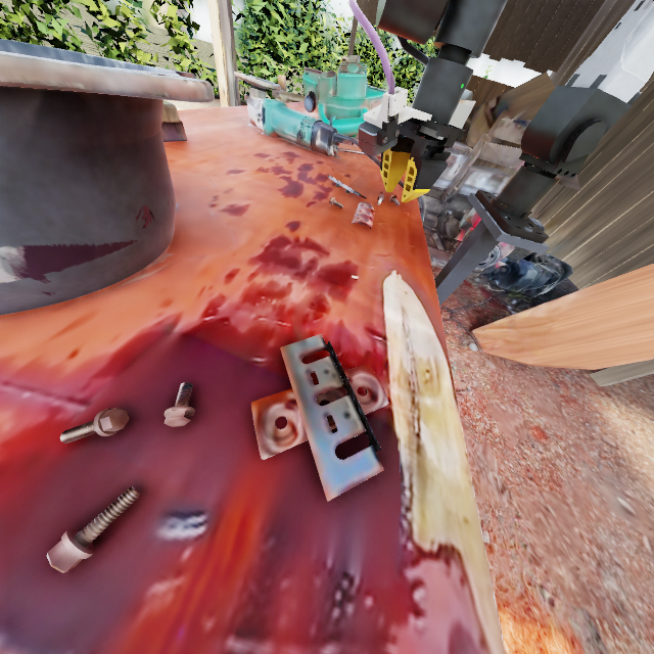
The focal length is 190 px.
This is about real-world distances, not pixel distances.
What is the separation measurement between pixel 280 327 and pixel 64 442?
112 mm

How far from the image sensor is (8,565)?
66mm

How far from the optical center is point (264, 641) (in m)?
0.066

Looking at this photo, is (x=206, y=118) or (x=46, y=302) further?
(x=206, y=118)

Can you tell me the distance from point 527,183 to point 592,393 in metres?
1.696

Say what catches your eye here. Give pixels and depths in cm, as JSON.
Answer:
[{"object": "green angle grinder", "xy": [281, 122], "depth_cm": 44.8}, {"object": "slotted metal plate", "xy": [320, 433], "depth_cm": 9.7}, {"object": "loose bolt", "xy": [182, 416], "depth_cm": 9.1}, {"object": "screw", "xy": [71, 555], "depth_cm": 6.3}]

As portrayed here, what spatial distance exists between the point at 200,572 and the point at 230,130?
705mm

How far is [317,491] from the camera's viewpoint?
0.302 feet

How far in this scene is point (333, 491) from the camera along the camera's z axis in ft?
0.279

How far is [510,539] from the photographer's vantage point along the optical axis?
0.684 metres

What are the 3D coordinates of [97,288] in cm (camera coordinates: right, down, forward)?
(-15.8, -2.6, 13.2)

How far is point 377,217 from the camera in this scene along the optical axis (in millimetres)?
303

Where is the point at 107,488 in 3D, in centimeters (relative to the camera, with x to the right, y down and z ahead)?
(-9.2, 6.8, 8.1)

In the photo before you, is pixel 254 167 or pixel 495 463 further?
pixel 495 463

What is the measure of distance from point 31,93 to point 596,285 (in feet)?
5.461

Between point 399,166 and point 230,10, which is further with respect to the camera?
point 230,10

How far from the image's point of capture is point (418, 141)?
0.845 ft

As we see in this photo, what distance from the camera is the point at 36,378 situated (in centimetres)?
9.9
